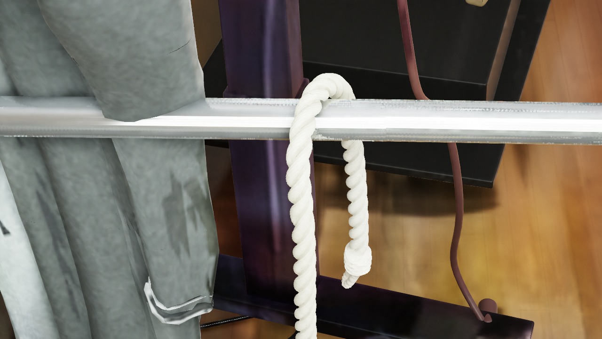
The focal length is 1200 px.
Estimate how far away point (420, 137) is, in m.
0.61
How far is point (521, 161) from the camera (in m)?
1.83
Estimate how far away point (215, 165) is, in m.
1.87
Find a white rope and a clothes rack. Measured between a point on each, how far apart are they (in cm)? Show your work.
White rope: at (304, 286), depth ~ 65.3 cm
Clothes rack: at (383, 118), depth ~ 60.7 cm
Offset in the image plane ~ 9.8 cm
Depth offset = 65.3 - 60.7 = 4.6 cm
Total distance = sqrt(offset in the image plane**2 + depth offset**2) = sqrt(9.8**2 + 4.6**2) = 10.8 cm
